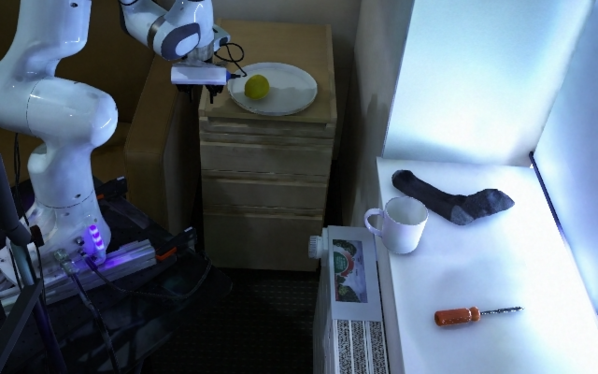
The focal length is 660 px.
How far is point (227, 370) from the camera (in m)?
2.070
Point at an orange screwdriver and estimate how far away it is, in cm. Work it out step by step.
Position in the image: (475, 313)
Opposite edges: (434, 319), (525, 308)
Apparent span = sqrt((525 - 434)^2 + (319 - 308)^2) = 92 px
Actual span: about 19.2 cm
Distance = focal length * actual span / apparent span = 660 * 19.2 / 92 = 137.7 cm
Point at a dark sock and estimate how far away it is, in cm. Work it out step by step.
Position in the image: (436, 198)
Opposite edges: (399, 190), (499, 211)
Apparent span = sqrt((499 - 399)^2 + (211 - 190)^2) = 102 px
Actual span: about 23.8 cm
Distance = focal length * actual span / apparent span = 660 * 23.8 / 102 = 154.0 cm
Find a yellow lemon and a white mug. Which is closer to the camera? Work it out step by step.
Yellow lemon: pixel (255, 91), depth: about 187.0 cm
White mug: pixel (406, 218), depth: about 146.4 cm
Comparison: 146.4 < 187.0
Closer: white mug
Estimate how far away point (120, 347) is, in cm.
125.4
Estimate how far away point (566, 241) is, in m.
1.432
